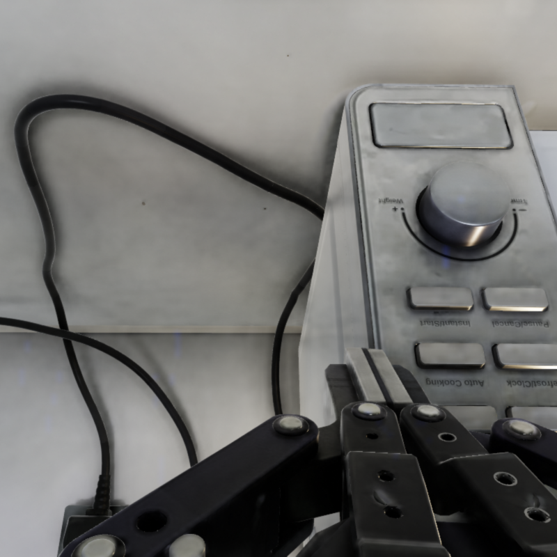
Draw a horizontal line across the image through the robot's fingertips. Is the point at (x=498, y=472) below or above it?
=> In the image, the point at (x=498, y=472) is below the robot's fingertips.
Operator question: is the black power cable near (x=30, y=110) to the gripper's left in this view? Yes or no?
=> yes
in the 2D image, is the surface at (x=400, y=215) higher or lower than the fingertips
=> The surface at (x=400, y=215) is higher in the 2D image.
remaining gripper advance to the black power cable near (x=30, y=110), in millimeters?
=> About 127 millimeters, forward only.
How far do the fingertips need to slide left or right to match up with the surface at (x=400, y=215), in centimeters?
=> 2.6 centimeters to the right, roughly.
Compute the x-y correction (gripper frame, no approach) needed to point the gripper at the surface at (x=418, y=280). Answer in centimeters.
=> Move 2.9 centimeters to the right and 2.1 centimeters up.
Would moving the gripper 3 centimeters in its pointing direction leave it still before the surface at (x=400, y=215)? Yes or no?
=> yes
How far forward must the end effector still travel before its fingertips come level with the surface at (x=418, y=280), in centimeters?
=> It's 3.9 centimeters.
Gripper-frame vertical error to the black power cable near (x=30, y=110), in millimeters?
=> You'd move 84 millimeters up.
